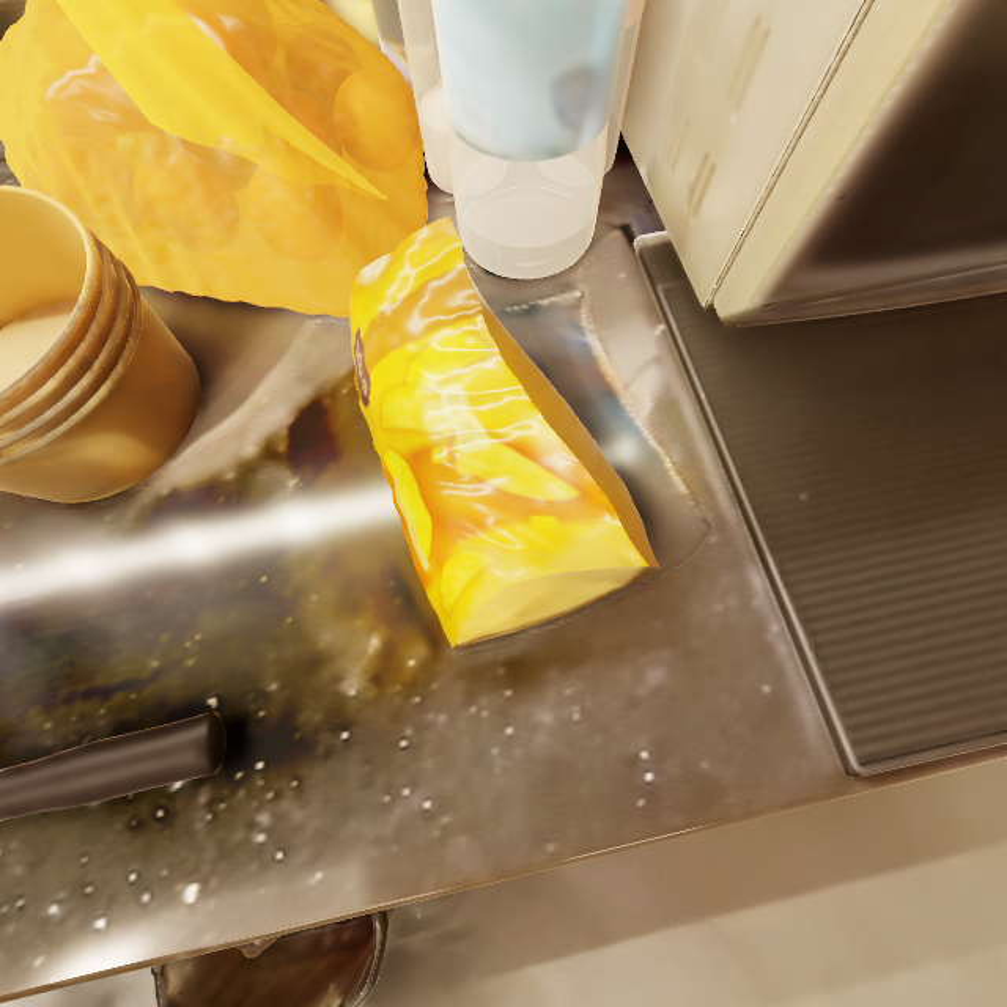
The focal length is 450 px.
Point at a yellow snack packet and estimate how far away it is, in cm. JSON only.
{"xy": [553, 505], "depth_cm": 18.8}
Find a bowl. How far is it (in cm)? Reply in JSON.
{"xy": [30, 433], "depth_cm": 19.3}
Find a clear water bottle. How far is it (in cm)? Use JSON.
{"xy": [499, 96], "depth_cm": 20.6}
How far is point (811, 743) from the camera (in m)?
0.21
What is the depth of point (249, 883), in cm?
19.5
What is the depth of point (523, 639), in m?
0.23
